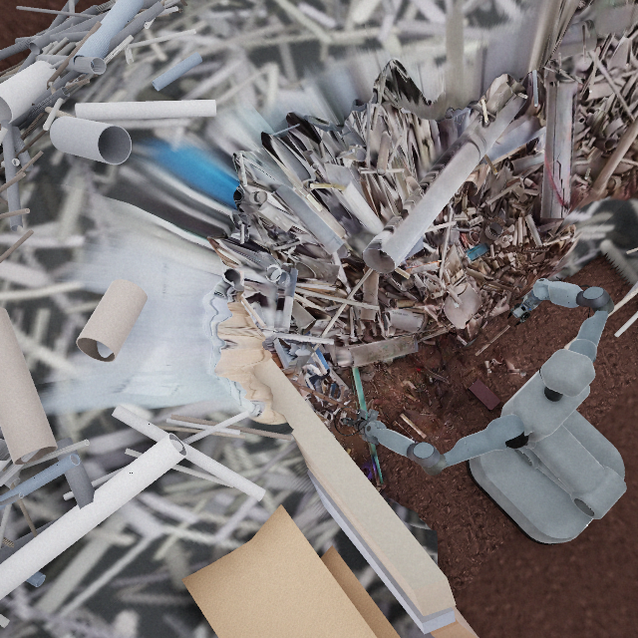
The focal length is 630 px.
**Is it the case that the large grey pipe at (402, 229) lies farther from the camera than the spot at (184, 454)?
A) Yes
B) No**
A

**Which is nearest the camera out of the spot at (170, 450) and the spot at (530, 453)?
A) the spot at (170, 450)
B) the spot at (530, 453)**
A

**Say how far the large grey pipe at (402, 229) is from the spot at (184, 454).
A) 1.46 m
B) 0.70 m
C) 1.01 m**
A

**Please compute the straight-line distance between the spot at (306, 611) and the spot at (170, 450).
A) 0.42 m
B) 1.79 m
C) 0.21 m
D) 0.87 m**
D

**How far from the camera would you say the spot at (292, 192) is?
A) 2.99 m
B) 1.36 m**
A

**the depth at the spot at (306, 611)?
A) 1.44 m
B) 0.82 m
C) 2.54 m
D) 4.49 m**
C

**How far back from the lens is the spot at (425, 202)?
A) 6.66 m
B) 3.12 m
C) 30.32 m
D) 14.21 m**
B

